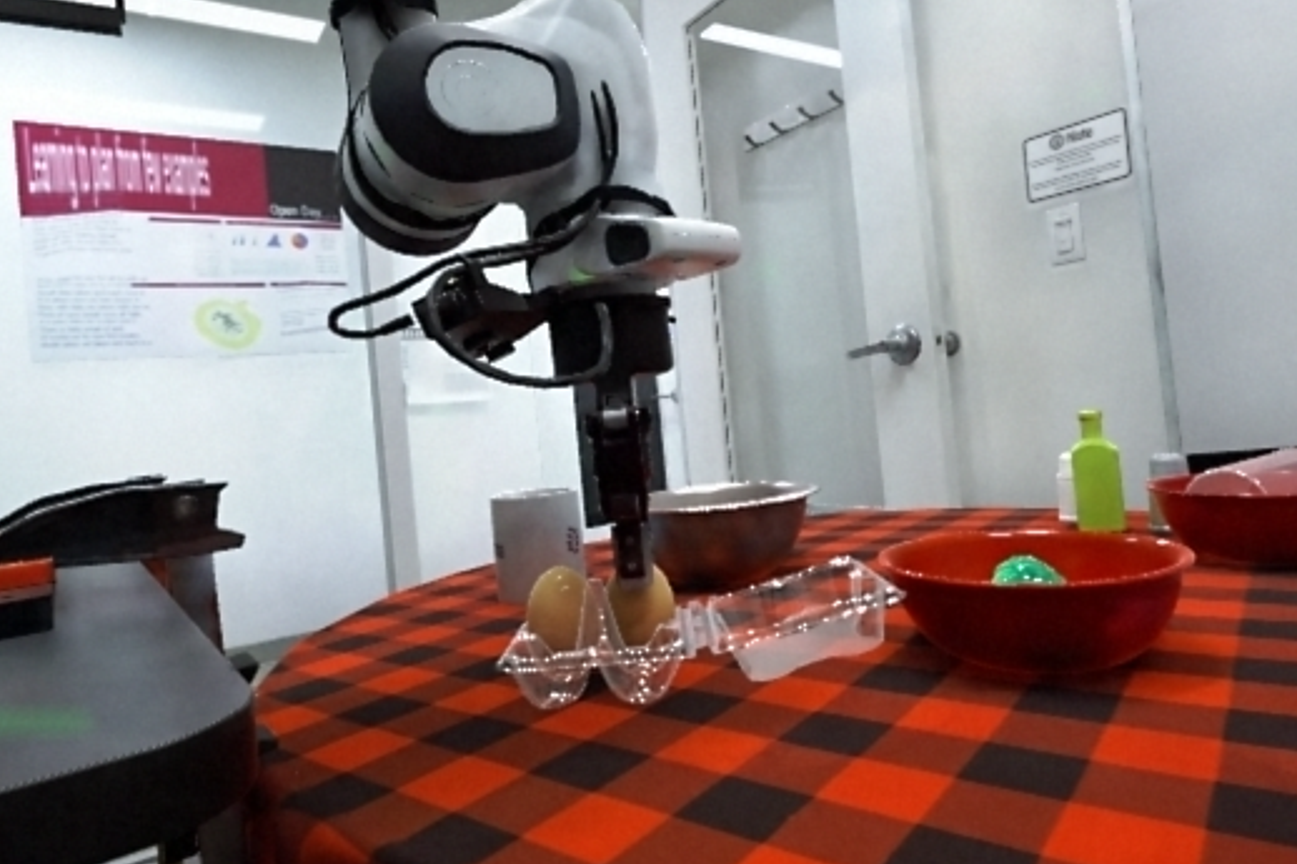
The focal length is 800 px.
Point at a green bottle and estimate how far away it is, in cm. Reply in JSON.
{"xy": [1102, 502], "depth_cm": 78.7}
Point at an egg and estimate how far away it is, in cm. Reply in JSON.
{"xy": [554, 609], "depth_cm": 47.6}
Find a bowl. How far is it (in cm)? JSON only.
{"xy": [694, 519], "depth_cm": 68.0}
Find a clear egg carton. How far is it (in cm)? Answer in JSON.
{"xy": [767, 649], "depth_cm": 42.3}
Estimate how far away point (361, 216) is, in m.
0.514
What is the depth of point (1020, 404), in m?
1.753
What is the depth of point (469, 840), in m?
0.309
